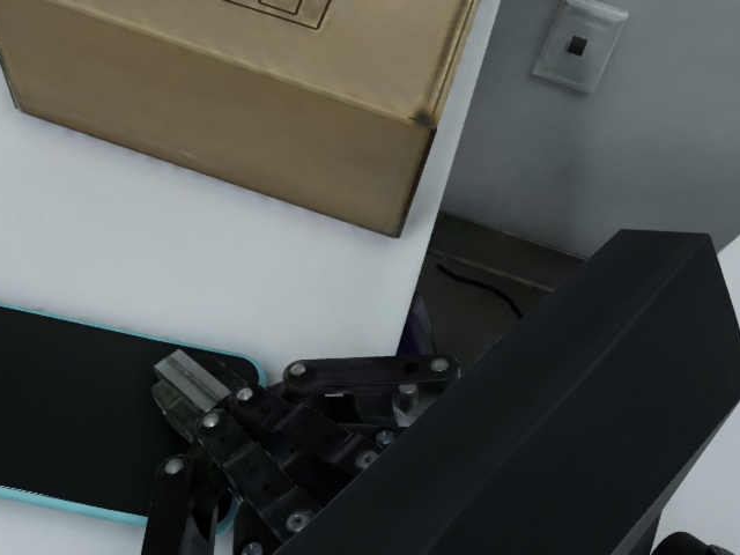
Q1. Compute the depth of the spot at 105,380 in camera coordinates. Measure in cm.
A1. 29.9 cm

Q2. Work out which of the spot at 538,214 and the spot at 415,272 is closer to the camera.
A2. The spot at 415,272

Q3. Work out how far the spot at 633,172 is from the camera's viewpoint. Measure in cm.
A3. 99.0 cm

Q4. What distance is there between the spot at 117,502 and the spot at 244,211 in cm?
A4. 13.7 cm

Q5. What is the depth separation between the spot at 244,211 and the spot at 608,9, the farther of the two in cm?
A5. 44.0 cm

